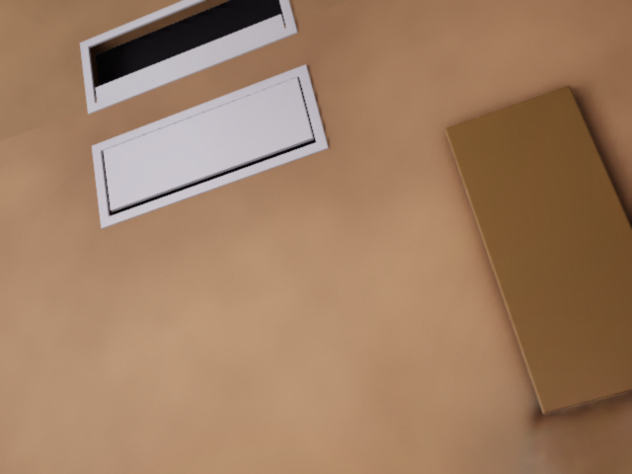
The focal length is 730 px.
[request] Please verify whether the lens is less than 100 cm from pixel (280,429).
[reply] yes
[request] Please verify whether the lens is less than 100 cm from pixel (624,461).
[reply] yes
[request] From the camera's point of view, is pixel (498,412) more than 30 cm away?
[reply] yes
[request] What distance separates pixel (388,314) from the camera in centimeters?
[reply] about 72 cm
[request] Find the distance between pixel (169,273) and the camera. Report lengths in centimeters.
[reply] about 81 cm
[request] What's the distance between pixel (434,40) and pixel (280,429) in centimeters?
[reply] about 45 cm
[request] From the viewpoint of this shot, is pixel (263,285) under 190 cm away?
[reply] yes
[request] What is the distance between the camera and pixel (434,40) in centimeters?
[reply] about 81 cm
